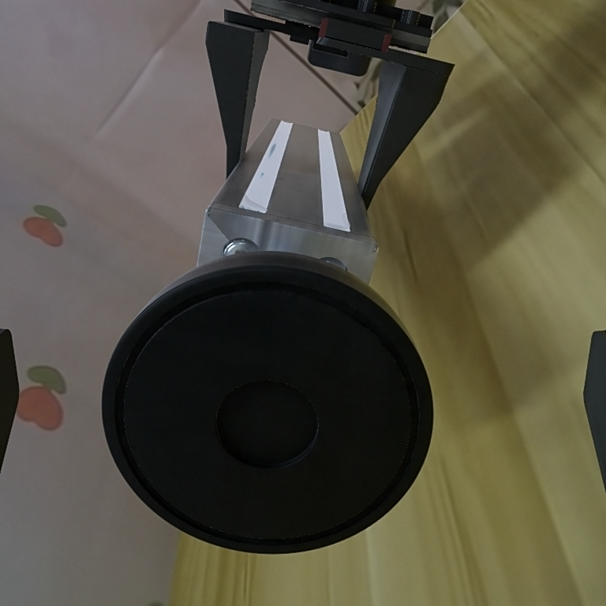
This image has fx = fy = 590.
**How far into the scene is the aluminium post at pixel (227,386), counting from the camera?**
The depth at the aluminium post at pixel (227,386) is 10.0 cm.

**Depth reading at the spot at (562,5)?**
The spot at (562,5) appears at a camera distance of 39.3 cm.

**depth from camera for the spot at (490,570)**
Relative to the camera, the spot at (490,570) sits at a depth of 22.1 cm.

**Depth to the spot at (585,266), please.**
The spot at (585,266) has a depth from the camera of 26.2 cm.

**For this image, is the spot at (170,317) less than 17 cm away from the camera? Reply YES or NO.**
YES

